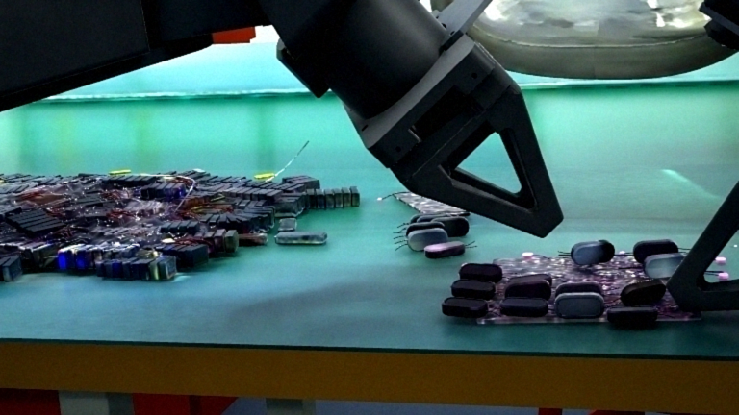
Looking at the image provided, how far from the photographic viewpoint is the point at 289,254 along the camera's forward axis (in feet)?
2.500

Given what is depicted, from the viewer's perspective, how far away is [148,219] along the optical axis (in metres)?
0.800

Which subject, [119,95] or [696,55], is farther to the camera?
[119,95]

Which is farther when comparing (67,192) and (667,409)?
(67,192)

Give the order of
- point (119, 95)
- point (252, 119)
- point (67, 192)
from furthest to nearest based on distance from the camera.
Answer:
point (119, 95), point (252, 119), point (67, 192)

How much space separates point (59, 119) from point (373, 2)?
0.750 m

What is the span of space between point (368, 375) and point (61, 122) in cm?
75.0

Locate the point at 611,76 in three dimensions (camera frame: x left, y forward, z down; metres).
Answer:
(-0.126, 0.737, -0.068)

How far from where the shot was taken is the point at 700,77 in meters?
1.230

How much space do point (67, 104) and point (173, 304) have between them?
29.89 inches

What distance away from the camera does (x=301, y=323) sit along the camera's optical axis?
25.20 inches

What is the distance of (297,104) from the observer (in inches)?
50.93

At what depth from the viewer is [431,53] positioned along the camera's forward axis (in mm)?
624

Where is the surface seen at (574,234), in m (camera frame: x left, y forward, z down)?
(-0.110, 0.759, 0.015)

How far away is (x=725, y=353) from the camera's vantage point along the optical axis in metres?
0.561

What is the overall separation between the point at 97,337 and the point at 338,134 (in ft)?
1.653

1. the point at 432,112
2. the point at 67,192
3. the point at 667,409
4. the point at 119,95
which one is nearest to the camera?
the point at 667,409

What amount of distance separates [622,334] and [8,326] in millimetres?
286

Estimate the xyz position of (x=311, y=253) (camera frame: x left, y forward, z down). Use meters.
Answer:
(0.031, 0.761, 0.025)

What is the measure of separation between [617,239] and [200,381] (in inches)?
9.52

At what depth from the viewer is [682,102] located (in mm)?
1156

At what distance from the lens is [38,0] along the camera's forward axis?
547 millimetres
